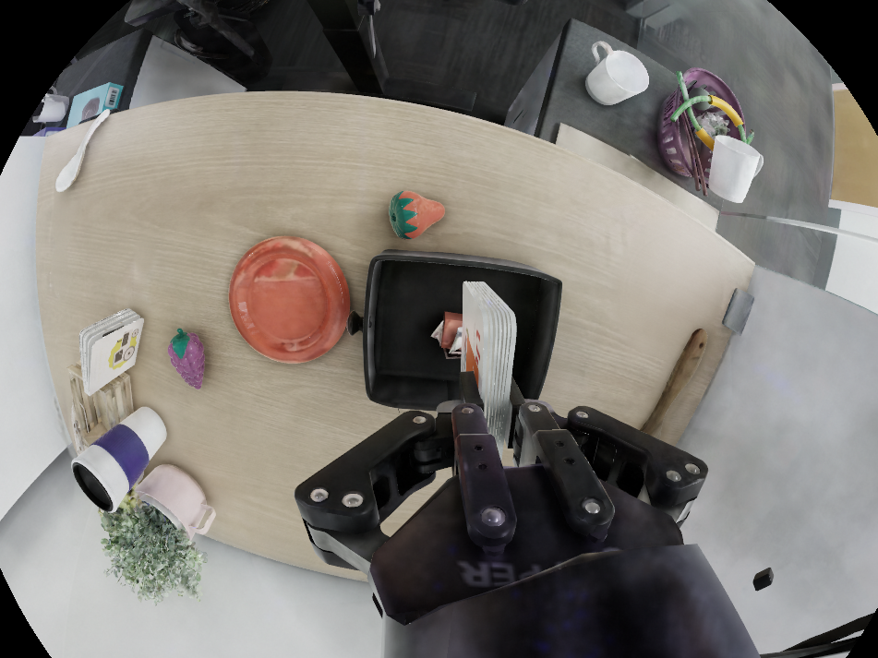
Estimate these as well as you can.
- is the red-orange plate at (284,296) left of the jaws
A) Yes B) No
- A)
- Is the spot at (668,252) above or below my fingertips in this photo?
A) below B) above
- B)
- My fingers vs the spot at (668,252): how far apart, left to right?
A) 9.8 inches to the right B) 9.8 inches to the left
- A)
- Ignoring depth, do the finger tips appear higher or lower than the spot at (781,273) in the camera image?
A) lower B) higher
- A)
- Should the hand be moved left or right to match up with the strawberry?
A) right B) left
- B)
